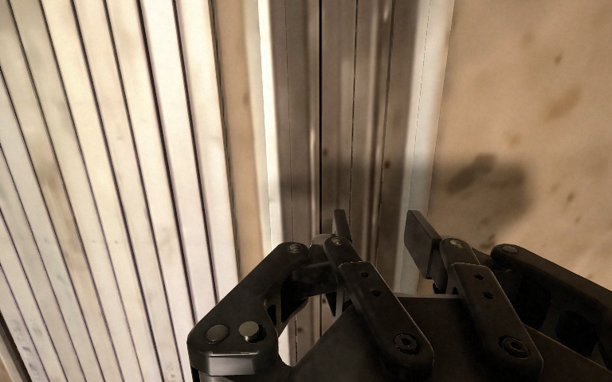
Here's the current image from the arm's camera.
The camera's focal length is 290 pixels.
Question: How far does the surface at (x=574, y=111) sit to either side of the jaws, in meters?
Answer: 0.153m right

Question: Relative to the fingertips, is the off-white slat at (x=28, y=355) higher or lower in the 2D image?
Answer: Lower

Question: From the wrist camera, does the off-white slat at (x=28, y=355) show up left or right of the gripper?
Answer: Left

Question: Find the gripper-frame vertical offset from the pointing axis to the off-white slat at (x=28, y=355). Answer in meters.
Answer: 0.190m down

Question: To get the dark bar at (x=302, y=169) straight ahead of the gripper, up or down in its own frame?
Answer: Up

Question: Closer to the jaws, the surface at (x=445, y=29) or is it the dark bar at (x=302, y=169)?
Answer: The dark bar at (x=302, y=169)

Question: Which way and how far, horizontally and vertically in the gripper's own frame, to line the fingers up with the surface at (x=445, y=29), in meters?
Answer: 0.049m right, 0.112m up

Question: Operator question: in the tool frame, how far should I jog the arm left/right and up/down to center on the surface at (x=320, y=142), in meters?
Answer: 0.031m left, 0.036m up

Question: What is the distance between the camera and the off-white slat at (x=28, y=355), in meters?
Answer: 0.304m

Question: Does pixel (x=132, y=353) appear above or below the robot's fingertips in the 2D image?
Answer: Below

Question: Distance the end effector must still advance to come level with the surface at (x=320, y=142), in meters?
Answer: 0.068m

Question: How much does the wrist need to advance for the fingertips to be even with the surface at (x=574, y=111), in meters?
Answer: 0.069m

